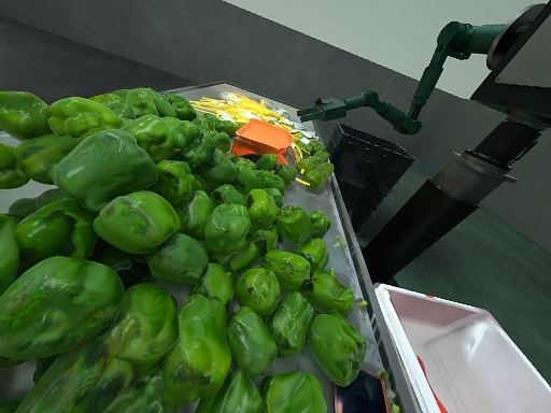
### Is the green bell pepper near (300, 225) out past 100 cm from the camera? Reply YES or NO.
NO

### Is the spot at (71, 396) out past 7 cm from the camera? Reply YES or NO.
YES

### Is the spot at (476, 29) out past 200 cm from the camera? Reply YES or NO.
NO

